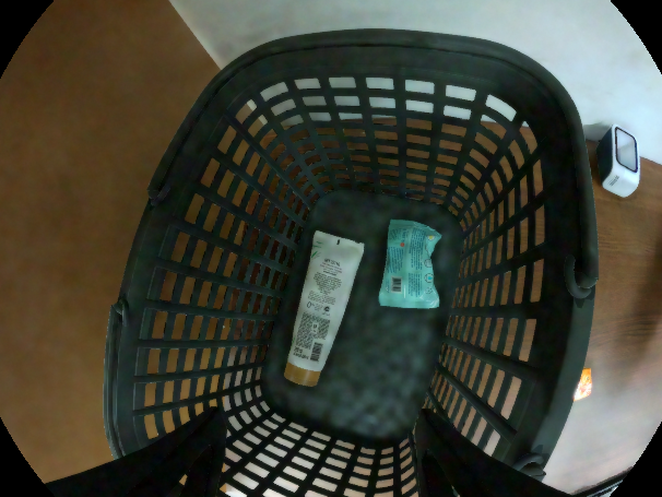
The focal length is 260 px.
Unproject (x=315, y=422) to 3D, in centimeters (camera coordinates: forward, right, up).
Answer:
(31.5, -2.3, -25.3)

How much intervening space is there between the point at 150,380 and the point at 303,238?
0.920 feet

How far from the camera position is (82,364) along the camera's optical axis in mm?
158

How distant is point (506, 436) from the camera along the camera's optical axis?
3.50 inches

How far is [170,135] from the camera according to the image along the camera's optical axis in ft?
0.920

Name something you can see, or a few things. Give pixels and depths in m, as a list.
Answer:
- barcode scanner (609, 172): 0.260 m
- grey plastic basket (347, 400): 0.316 m

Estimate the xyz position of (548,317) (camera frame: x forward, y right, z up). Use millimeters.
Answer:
(97, 114, -36)

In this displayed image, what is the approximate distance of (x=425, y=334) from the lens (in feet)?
1.032

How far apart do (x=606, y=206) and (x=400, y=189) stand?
1.452 ft

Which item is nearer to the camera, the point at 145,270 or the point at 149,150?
the point at 145,270

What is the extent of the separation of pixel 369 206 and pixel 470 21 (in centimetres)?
32.4

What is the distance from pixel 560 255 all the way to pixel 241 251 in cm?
27.6

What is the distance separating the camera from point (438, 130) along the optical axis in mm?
213

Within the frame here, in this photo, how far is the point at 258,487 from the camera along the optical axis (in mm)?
164

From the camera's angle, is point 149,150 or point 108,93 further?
point 149,150

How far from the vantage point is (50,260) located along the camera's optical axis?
13.6 centimetres

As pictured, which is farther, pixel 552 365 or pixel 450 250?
pixel 450 250

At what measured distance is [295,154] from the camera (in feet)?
0.981
